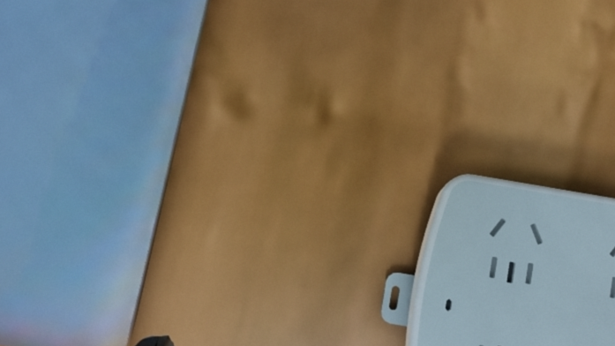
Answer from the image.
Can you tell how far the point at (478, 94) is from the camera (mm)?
Approx. 350 millimetres.
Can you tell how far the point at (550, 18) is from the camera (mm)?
Approx. 352 millimetres.
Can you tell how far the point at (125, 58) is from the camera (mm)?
Approx. 347 millimetres.
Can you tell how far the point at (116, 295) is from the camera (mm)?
Approx. 339 millimetres.
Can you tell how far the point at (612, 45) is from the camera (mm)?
Approx. 350 millimetres.
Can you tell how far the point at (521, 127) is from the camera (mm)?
Approx. 348 millimetres.
